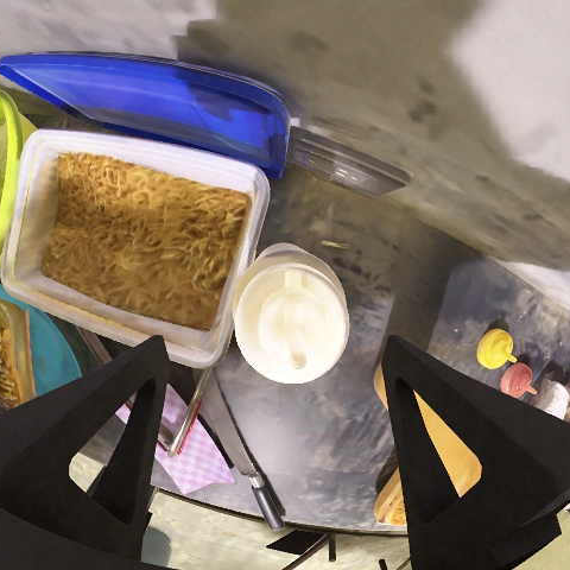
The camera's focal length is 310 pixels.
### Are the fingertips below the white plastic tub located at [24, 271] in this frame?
yes

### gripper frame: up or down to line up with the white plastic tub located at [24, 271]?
down

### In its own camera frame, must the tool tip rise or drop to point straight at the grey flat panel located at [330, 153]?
up

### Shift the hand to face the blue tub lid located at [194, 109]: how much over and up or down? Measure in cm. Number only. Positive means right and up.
(-6.1, 8.3)

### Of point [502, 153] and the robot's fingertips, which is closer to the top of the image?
point [502, 153]

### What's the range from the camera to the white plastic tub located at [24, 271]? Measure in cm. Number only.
26.5

